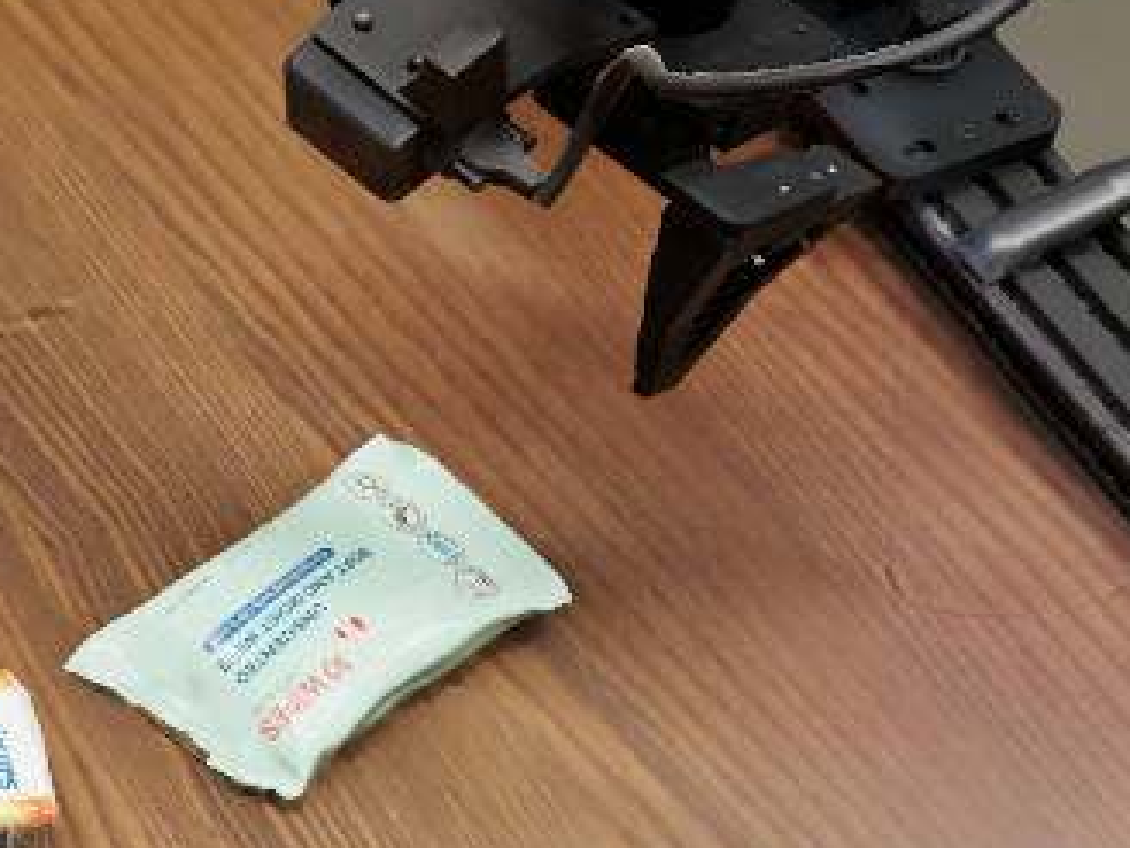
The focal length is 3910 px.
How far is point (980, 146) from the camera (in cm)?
121.7
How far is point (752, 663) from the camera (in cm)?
112.3
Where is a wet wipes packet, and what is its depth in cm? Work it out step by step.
Position in the image: (353, 646)
Edges: (250, 534), (382, 718)
Size in the image = sqrt((382 - 250)**2 + (718 - 534)**2) = 226 px
Physical size ~ 6.7 cm
Depth = focal length * physical size / size in the image = 3910 * 6.7 / 226 = 115.9 cm
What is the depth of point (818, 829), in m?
1.09
